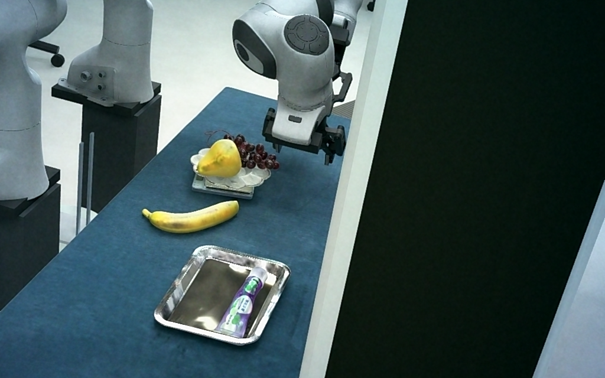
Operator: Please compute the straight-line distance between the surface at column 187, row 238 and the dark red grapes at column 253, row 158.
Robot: roughly 0.26 m
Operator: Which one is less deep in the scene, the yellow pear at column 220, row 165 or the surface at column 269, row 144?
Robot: That would be the yellow pear at column 220, row 165.
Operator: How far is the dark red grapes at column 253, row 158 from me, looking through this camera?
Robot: Close to 1.87 m.
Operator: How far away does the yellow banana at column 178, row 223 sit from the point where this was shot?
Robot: Maybe 1.69 m.
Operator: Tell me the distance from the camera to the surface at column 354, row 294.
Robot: About 0.91 m from the camera.
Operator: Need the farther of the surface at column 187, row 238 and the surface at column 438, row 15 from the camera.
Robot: Farther: the surface at column 187, row 238
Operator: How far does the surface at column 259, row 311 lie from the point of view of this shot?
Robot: Depth: 1.53 m.
